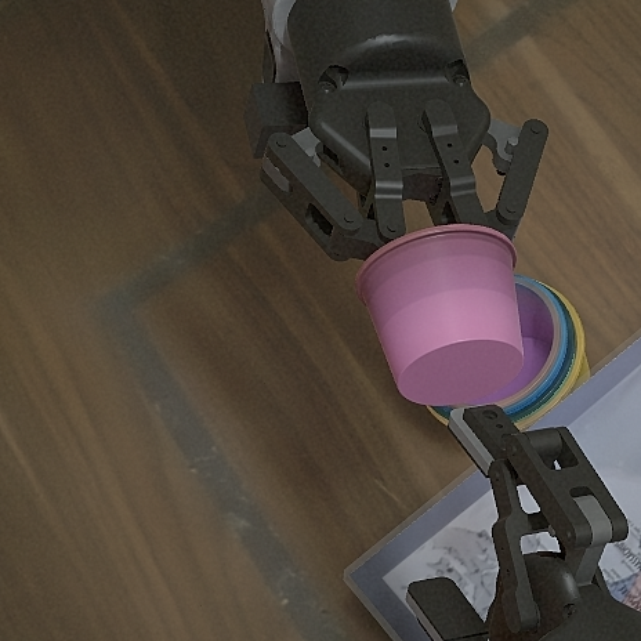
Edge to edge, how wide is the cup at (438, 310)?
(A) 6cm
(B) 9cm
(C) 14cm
(A)
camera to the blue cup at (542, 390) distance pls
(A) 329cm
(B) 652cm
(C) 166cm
(C)
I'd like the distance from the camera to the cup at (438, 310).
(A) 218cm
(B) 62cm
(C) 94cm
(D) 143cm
(D)
